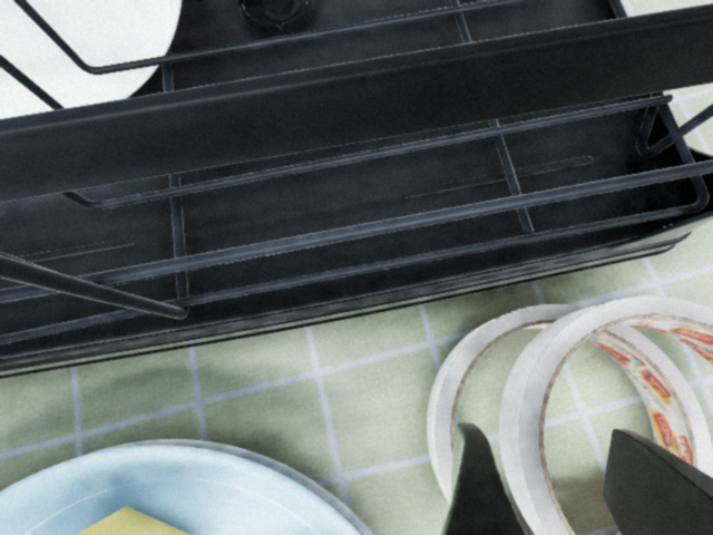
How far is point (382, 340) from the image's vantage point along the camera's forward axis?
6.34 inches

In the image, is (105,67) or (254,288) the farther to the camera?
(105,67)

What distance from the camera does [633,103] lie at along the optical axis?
0.144m

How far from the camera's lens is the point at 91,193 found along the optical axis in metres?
0.168

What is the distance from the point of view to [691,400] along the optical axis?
135 mm

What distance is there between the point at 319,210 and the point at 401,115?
4.62 inches

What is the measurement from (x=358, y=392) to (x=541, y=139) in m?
0.129

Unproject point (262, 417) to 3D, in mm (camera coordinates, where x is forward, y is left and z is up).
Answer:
(155, 36, -58)

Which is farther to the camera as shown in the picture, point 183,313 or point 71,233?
point 71,233

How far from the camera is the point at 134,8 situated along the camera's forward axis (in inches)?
6.01

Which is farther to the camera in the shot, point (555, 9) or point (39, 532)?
point (555, 9)

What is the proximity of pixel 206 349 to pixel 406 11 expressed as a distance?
6.97 inches

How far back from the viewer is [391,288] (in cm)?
15.2

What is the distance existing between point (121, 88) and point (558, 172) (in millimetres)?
185

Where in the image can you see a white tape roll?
(534, 367)

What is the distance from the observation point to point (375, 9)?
190mm

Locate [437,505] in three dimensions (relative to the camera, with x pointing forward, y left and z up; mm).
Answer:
(146, -29, -86)

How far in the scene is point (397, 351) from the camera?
0.160 metres
